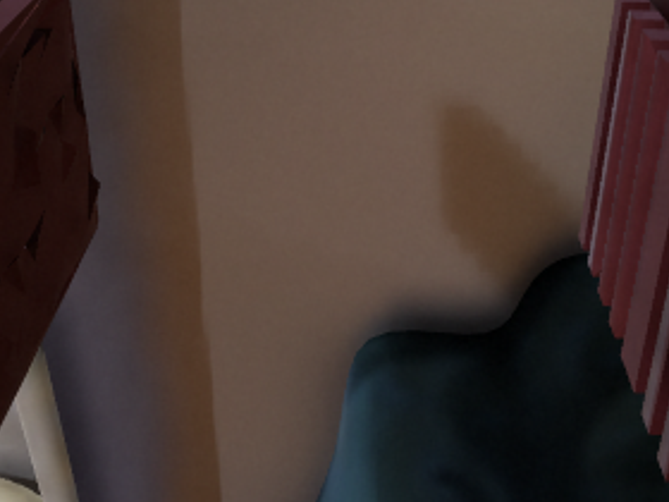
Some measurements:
Depth estimate for the spot at pixel (149, 338), please.
a) 20 centimeters b) 55 centimeters c) 33 centimeters
a
depth of the spot at pixel (426, 68)
a) 22 centimeters b) 11 centimeters c) 16 centimeters
c
The spot at pixel (493, 488) — depth?
a) 54 centimeters b) 11 centimeters c) 32 centimeters d) 19 centimeters
d
